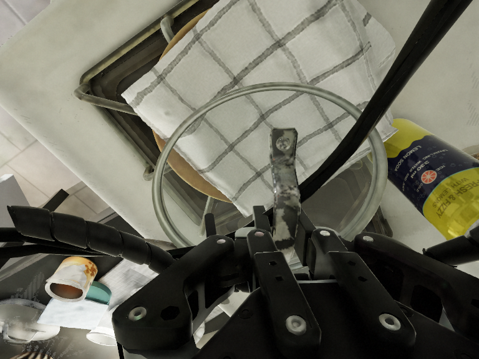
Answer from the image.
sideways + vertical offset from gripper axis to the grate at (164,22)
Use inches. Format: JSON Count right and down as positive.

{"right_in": -3.1, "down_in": -5.3}

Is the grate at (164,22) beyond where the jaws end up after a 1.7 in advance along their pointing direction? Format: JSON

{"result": true}

